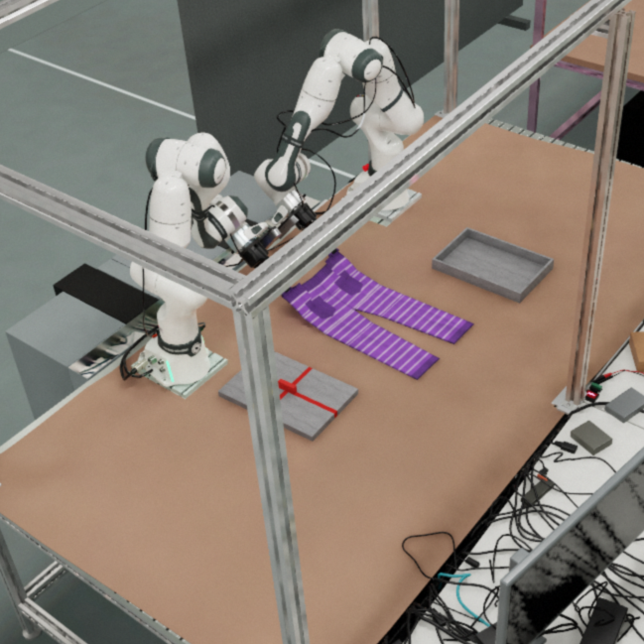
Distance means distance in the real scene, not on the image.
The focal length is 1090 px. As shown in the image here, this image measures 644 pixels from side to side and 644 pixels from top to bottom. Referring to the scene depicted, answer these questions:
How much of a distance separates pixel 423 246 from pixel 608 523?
150.6 centimetres

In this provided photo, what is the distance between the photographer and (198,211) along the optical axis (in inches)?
122.73

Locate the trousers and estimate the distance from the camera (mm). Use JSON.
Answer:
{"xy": [339, 320], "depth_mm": 3361}

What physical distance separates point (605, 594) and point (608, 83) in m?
1.178

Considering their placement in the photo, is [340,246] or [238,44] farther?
[238,44]

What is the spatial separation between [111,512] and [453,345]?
111.7cm

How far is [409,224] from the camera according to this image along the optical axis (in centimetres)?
373.8

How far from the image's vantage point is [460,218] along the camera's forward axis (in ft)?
12.291

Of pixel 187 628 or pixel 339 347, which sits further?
pixel 339 347

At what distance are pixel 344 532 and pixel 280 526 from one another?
850 millimetres

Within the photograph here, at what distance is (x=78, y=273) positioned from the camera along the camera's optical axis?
3931mm

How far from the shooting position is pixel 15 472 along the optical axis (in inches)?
116.61

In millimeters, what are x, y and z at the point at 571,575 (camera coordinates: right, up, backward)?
(530, -539, -2302)

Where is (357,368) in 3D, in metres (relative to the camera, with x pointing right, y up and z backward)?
(0.105, -0.137, -3.197)

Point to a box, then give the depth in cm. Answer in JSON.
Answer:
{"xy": [461, 258], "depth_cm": 356.6}

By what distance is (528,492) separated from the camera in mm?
2783

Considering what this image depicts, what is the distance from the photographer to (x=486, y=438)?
2.952m

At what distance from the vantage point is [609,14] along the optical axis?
227.6cm

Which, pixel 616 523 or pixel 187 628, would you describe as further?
pixel 187 628
